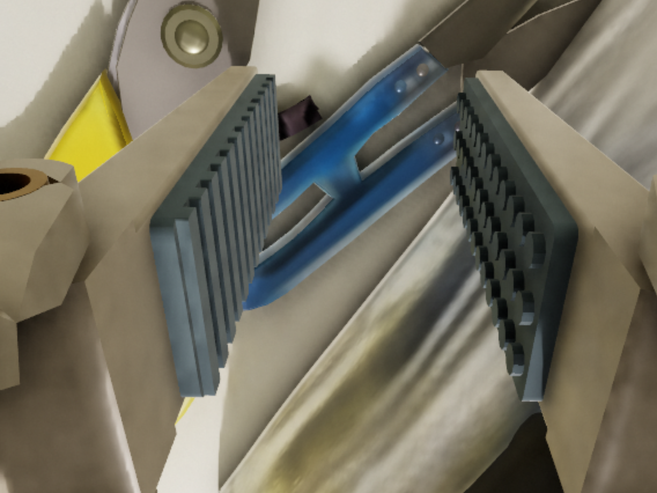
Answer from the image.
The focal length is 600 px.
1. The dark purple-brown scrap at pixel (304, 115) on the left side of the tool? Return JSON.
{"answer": true}
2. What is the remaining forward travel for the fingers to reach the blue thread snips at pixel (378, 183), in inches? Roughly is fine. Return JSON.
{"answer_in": 1}
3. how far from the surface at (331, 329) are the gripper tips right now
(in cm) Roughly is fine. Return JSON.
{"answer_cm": 6}
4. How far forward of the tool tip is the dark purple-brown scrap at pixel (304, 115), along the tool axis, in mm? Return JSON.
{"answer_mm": 23}
